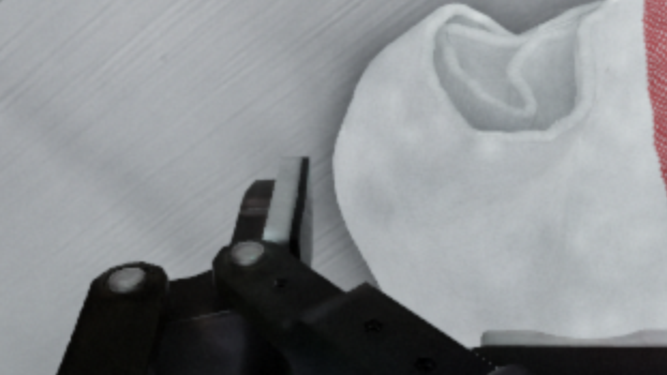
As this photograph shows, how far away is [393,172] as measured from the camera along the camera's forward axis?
0.601ft

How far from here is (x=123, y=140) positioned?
0.237 metres

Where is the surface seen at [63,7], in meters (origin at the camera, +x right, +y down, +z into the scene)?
(-0.089, -0.060, 0.215)

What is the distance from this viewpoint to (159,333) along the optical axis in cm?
10.0

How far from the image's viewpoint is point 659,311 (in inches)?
8.93

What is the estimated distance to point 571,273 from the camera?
0.676ft

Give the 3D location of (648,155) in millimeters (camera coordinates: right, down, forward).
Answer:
(98, -11, 211)

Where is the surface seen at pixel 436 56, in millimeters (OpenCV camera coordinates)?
(30, -39, 193)

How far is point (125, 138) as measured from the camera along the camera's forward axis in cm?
23.6

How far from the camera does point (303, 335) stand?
0.300 ft

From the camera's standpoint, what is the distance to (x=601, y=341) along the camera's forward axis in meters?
0.096

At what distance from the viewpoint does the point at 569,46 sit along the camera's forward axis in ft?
0.628
